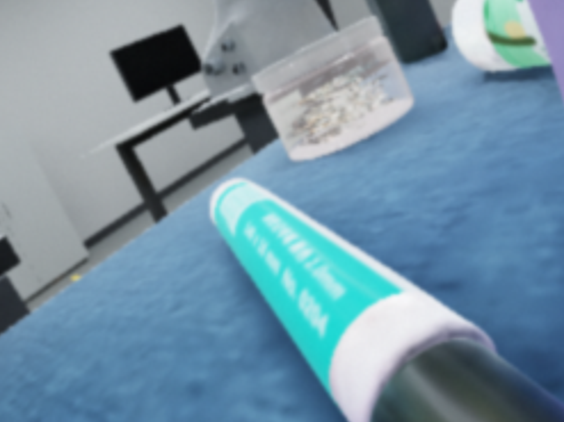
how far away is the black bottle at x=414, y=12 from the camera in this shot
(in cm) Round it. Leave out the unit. 29
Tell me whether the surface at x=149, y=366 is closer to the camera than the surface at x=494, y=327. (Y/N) N.
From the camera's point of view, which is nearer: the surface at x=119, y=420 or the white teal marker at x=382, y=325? white teal marker at x=382, y=325
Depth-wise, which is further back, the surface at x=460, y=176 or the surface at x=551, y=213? surface at x=460, y=176
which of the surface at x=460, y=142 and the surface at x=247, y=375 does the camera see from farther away surface at x=460, y=142
